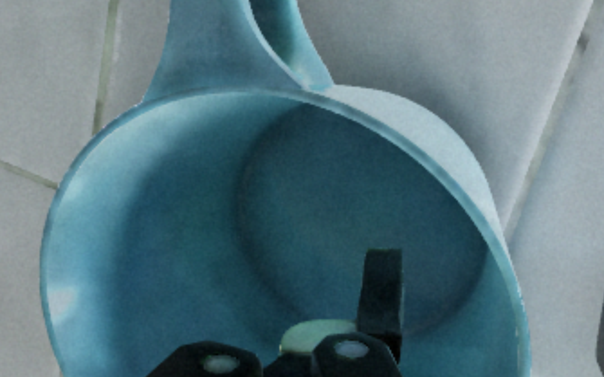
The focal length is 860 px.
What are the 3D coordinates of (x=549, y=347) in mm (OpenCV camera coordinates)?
(62, 40, 209)

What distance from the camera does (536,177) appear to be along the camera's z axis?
197 millimetres

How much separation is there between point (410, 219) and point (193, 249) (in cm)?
5.3

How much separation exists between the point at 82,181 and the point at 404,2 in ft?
0.27

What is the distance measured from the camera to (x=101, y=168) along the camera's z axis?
0.17 metres

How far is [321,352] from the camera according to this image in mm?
121

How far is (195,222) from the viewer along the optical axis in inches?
8.23

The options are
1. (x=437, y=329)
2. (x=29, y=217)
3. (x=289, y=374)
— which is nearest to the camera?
(x=289, y=374)

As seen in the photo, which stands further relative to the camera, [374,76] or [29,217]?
[29,217]

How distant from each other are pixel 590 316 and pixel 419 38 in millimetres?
79

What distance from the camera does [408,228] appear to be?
0.21 m

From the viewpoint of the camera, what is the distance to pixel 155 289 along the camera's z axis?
0.20 metres

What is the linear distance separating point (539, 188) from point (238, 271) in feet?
0.26

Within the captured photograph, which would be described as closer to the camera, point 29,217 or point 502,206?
point 502,206

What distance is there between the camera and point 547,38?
186mm

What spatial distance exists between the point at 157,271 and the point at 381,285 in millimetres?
71

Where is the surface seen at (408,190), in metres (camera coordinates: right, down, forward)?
(0.026, 0.000, 0.204)

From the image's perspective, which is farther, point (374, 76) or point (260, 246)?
point (260, 246)

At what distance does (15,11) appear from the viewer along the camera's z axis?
23.3cm

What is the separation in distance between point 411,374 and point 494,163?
0.178ft

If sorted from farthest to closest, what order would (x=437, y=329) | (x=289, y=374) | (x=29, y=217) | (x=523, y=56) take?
(x=29, y=217)
(x=437, y=329)
(x=523, y=56)
(x=289, y=374)

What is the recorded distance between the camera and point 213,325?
0.21 m

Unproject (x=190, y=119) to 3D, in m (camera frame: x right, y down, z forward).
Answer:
(-0.022, -0.014, 0.174)
